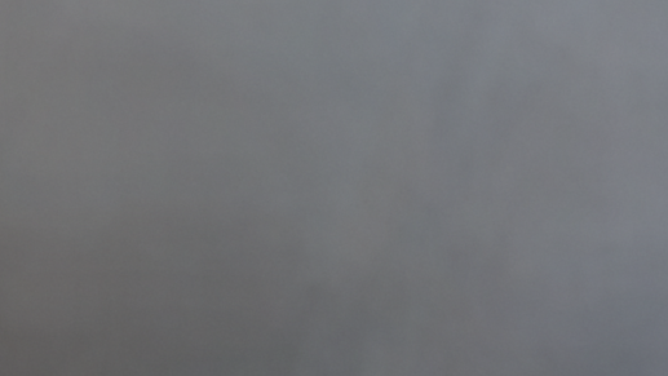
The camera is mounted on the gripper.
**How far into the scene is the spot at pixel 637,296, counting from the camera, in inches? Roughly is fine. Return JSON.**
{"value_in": 2}

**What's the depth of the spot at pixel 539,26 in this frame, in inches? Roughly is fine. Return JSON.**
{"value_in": 2}

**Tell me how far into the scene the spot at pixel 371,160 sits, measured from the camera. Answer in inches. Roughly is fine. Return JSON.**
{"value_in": 2}

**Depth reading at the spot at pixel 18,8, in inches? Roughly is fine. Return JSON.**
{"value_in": 2}

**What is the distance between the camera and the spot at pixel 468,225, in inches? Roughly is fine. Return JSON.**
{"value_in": 2}

